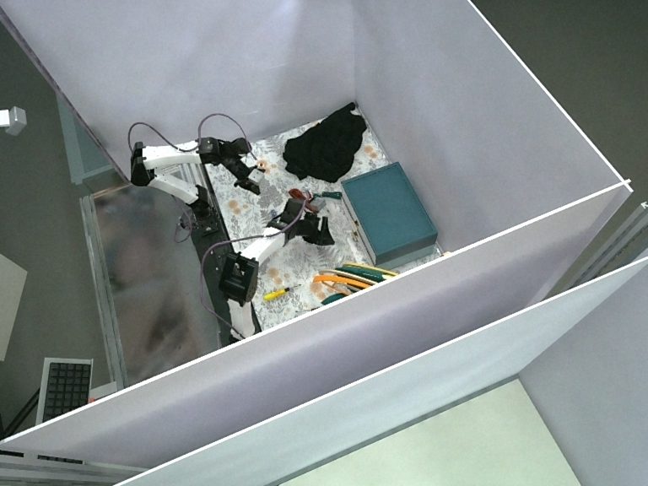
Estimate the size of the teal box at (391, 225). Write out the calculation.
Real size ≈ 36.3 cm
Endpoints: (371, 170), (406, 263)
Apparent size = sqrt((406 - 371)^2 + (263 - 170)^2) = 99 px
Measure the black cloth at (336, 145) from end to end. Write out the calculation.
Real size ≈ 39.0 cm
Endpoints: (290, 173), (366, 128)
Apparent size = sqrt((366 - 290)^2 + (173 - 128)^2) = 88 px
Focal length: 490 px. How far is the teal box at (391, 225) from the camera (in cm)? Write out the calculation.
Depth = focal length * real size / apparent size = 490 * 36.3 / 99 = 179.7 cm
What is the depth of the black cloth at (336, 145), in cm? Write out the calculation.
Depth = focal length * real size / apparent size = 490 * 39.0 / 88 = 217.2 cm
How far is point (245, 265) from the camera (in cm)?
140.2
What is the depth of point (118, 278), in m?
1.88
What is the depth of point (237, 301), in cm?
141.6
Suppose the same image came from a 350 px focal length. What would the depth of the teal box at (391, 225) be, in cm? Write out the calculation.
Depth = focal length * real size / apparent size = 350 * 36.3 / 99 = 128.3 cm
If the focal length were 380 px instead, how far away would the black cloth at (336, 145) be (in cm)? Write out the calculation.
Depth = focal length * real size / apparent size = 380 * 39.0 / 88 = 168.4 cm
